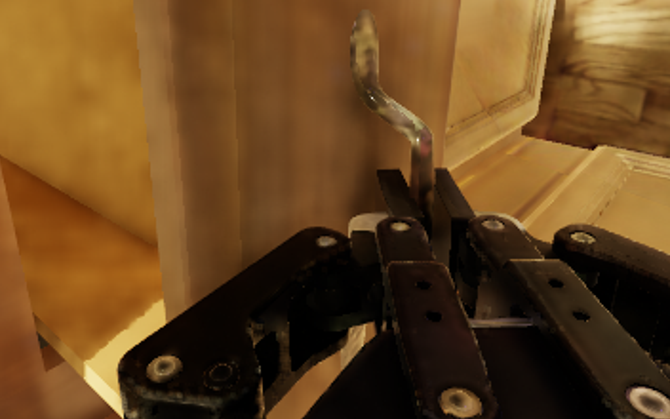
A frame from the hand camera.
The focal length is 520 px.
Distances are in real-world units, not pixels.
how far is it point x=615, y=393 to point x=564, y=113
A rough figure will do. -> 0.89 m
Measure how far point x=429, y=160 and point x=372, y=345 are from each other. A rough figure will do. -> 0.07 m
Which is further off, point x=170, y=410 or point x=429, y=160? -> Point x=429, y=160
